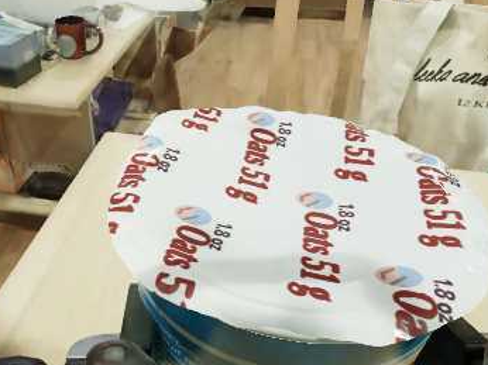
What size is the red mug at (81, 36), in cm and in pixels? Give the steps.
Physical size ≈ 12.3 cm
Edges: (57, 40), (102, 33)
Apparent size = sqrt((102 - 57)^2 + (40 - 33)^2) = 46 px
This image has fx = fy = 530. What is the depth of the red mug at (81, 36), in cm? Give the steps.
Depth = focal length * physical size / apparent size = 530 * 12.3 / 46 = 141.7 cm
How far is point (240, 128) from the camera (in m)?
0.167
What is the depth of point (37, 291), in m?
0.304
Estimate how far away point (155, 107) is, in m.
1.824
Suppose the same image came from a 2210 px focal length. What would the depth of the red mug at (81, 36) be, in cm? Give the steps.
Depth = focal length * physical size / apparent size = 2210 * 12.3 / 46 = 590.9 cm
